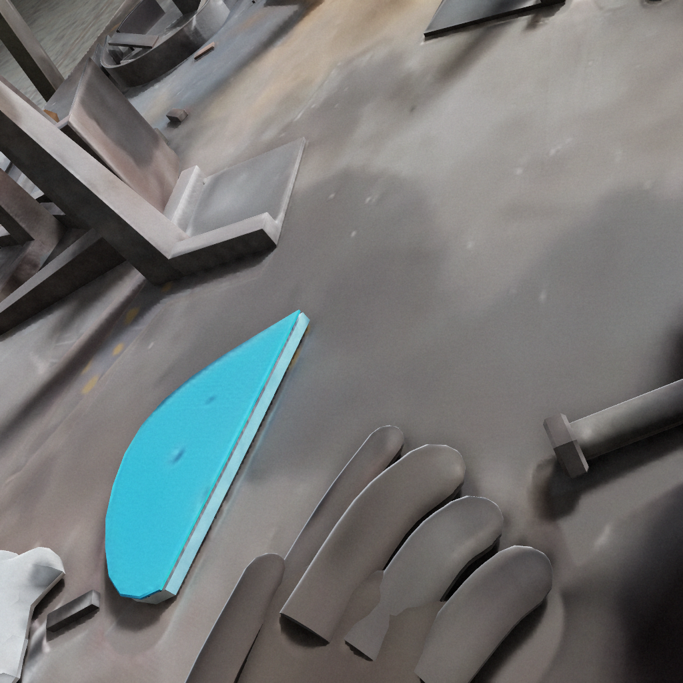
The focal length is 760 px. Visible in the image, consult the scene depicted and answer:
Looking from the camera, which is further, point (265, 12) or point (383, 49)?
point (265, 12)

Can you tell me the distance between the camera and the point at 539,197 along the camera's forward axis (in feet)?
1.309

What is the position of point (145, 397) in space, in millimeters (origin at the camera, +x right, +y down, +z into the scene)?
(-124, 36, 481)

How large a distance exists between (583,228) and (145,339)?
0.300 metres

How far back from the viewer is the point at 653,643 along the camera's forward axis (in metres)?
0.245

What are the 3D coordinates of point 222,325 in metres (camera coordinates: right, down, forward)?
(-0.076, -0.010, 0.484)

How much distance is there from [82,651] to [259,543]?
109 mm

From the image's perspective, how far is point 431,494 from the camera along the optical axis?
0.301 metres

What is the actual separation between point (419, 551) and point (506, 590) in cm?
3.6

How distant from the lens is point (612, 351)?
31.9cm

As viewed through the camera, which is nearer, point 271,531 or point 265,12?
point 271,531

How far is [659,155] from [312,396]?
21.0 cm

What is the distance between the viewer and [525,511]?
296 millimetres

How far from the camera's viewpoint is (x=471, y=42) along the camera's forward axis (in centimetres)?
53.1

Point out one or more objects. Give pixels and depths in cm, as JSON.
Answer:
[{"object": "metal bracket", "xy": [256, 209], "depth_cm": 54.1}, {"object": "small dark metal bar", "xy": [60, 613], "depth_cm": 39.2}, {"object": "hex bolt", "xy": [617, 430], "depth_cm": 27.8}, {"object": "dark work glove", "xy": [363, 595], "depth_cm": 28.1}]

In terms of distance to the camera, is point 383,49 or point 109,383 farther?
point 383,49

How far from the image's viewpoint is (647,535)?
26.6 centimetres

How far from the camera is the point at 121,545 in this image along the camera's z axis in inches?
15.23
